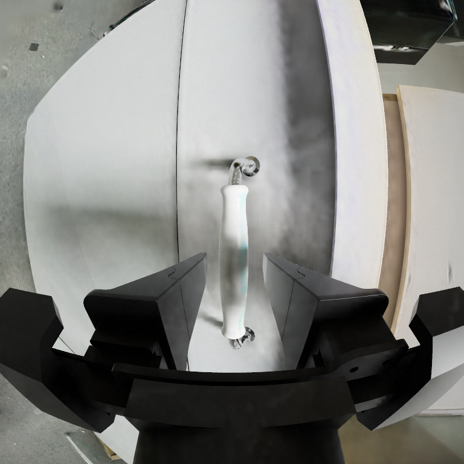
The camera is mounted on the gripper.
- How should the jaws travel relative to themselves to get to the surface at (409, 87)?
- 20.4 cm to the right, 14.4 cm up, 12.2 cm forward
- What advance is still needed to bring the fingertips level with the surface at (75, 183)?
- 17.1 cm
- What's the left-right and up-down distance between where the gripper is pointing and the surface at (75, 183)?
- 22.8 cm to the left, 1.1 cm up
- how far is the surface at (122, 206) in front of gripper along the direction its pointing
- 10.4 cm
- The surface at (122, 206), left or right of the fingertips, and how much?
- 11.8 cm to the left
